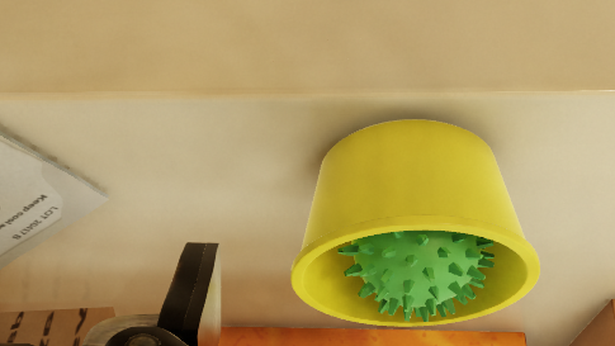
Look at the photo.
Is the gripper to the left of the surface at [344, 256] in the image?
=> No
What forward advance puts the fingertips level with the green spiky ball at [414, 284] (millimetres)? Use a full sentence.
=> Looking down the gripper's axis, the fingertips are behind the green spiky ball at [414, 284] by 13 millimetres.
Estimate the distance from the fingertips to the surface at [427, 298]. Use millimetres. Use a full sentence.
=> From the fingertips, the distance to the surface at [427, 298] comes to 23 millimetres.
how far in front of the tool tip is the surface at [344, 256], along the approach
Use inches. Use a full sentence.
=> Looking down the gripper's axis, the fingertips are behind the surface at [344, 256] by 1.7 inches.
